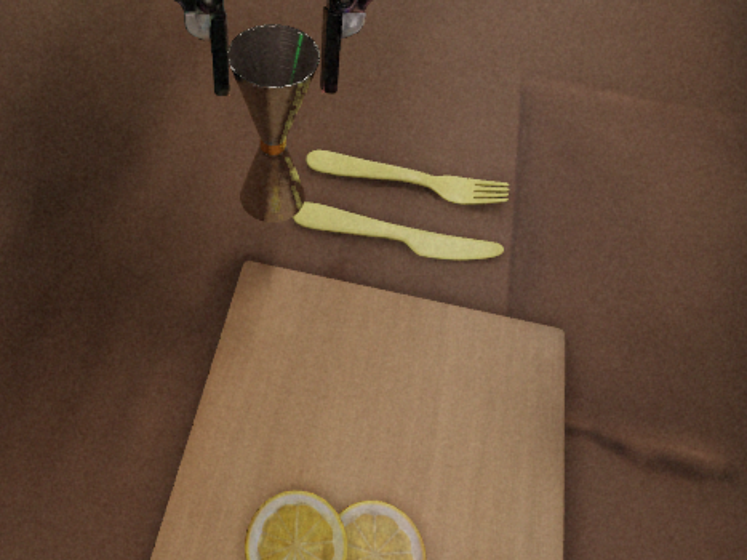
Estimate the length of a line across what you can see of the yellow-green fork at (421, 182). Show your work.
Physical span ≈ 16.3 cm
Edges: (307, 162), (501, 196)
Span in the image = √((501 − 307)² + (196 − 162)²) = 197 px
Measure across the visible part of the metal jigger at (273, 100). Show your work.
Physical span ≈ 12.2 cm
Edges: (273, 24), (273, 222)
Span in the image = 222 − 24 = 198 px
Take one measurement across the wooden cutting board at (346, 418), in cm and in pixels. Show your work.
Physical span ≈ 24.5 cm
Edges: (195, 418), (564, 418)
Span in the image = 564 − 195 = 369 px
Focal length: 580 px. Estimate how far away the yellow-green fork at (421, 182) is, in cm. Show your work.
Distance = focal length × physical span ÷ span in the image = 580 × 16.3 ÷ 197 = 48.0 cm
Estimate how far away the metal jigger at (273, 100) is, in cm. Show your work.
Distance = focal length × physical span ÷ span in the image = 580 × 12.2 ÷ 198 = 35.7 cm
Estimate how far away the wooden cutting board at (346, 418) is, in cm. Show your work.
Distance = focal length × physical span ÷ span in the image = 580 × 24.5 ÷ 369 = 38.5 cm
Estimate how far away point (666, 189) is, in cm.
50.0
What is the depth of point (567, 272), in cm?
45.8
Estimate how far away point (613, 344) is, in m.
0.430
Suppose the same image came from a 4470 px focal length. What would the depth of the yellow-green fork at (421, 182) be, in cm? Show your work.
Distance = focal length × physical span ÷ span in the image = 4470 × 16.3 ÷ 197 = 369.9 cm
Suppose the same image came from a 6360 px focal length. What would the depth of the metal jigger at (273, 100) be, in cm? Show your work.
Distance = focal length × physical span ÷ span in the image = 6360 × 12.2 ÷ 198 = 391.9 cm
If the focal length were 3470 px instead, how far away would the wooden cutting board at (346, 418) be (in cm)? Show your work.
Distance = focal length × physical span ÷ span in the image = 3470 × 24.5 ÷ 369 = 230.4 cm
